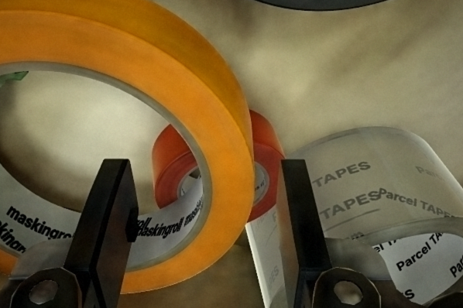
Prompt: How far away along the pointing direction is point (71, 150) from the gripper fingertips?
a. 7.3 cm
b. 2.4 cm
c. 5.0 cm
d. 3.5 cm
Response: d. 3.5 cm

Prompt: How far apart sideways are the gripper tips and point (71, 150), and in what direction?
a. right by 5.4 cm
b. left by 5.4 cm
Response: b. left by 5.4 cm

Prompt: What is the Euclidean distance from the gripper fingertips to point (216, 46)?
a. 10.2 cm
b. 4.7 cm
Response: b. 4.7 cm

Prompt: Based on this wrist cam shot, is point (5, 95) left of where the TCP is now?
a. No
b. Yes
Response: b. Yes

